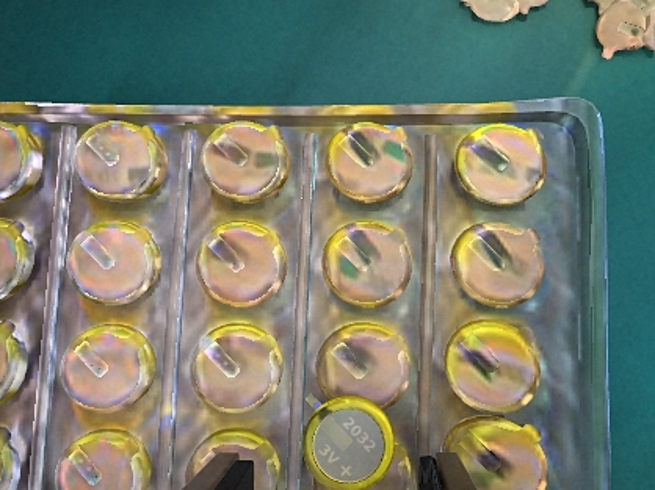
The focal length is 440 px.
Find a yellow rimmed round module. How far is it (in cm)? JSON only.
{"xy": [356, 448], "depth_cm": 9.9}
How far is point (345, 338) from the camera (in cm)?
10.5
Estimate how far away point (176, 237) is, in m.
0.109
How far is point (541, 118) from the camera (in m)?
0.111
